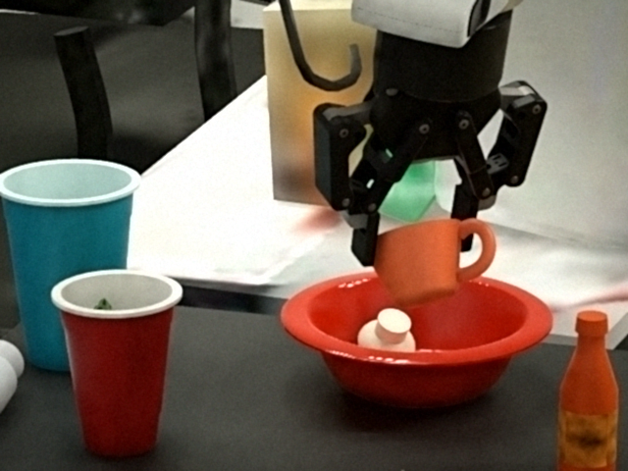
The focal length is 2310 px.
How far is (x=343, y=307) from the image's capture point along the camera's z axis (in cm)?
155.6

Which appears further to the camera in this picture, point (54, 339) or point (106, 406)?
point (54, 339)

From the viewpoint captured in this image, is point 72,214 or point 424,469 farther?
point 72,214

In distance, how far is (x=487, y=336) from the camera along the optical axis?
154.9 centimetres

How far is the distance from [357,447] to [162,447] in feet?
0.395

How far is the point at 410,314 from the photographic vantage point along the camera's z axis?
1574 millimetres

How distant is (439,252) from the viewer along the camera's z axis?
135.8 centimetres

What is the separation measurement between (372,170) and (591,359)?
0.554ft

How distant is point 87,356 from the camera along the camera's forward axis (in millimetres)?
1383

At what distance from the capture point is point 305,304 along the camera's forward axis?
4.989 ft

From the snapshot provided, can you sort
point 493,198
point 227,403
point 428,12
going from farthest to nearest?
1. point 227,403
2. point 493,198
3. point 428,12

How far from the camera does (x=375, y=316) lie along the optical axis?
1569mm

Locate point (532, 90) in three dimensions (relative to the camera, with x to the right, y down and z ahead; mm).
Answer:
(129, -85, 1361)

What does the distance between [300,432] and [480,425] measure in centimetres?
11.4

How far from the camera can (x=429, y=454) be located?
4.634 feet

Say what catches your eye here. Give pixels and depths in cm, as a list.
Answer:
- red cup (128, 372): 138.3 cm
- small orange cup (434, 272): 135.7 cm
- orange bottle (585, 426): 134.9 cm

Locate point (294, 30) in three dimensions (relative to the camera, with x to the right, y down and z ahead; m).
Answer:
(-0.010, -0.103, 1.168)

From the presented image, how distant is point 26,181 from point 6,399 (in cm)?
17.4
